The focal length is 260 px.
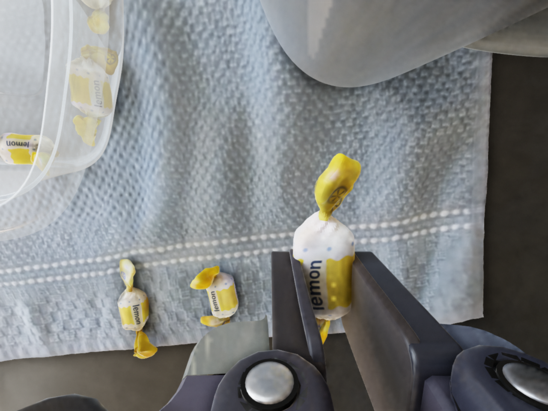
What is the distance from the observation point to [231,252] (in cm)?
14.9

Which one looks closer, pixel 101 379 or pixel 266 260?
pixel 266 260

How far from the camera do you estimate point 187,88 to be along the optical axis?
0.130m

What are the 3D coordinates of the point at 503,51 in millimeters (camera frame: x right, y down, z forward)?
(80, -54, 90)

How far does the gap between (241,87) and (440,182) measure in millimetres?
113

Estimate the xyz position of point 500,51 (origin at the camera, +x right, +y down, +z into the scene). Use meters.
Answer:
(0.079, -0.054, 0.090)

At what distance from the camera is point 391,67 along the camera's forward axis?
0.237 ft

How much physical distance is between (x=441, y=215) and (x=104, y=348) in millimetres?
220

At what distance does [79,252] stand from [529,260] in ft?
0.857

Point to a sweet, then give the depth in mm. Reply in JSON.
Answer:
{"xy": [327, 245], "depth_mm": 58}

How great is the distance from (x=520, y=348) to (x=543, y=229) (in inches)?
2.99

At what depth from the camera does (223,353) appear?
3.7cm

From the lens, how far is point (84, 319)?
165mm

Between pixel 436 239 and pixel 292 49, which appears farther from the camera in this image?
pixel 436 239

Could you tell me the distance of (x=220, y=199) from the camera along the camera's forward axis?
13.9 centimetres

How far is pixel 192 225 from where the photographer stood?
0.478 feet

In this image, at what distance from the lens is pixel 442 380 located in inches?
1.27

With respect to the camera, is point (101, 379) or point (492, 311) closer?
point (492, 311)
